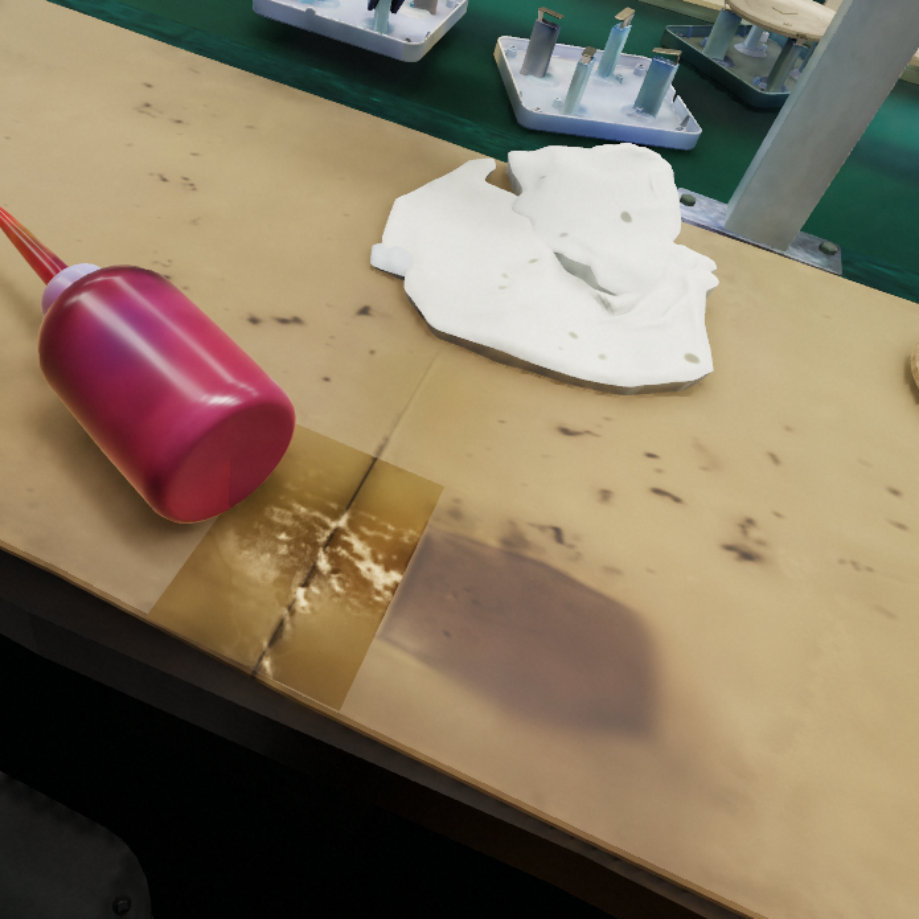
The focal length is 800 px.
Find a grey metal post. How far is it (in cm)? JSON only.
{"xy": [827, 91], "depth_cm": 46.2}
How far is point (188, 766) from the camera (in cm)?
97.7
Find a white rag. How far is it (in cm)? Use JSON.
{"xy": [641, 296], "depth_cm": 43.5}
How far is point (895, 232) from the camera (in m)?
0.585
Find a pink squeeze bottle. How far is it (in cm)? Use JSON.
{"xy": [135, 359], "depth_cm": 28.2}
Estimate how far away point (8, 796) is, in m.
0.591
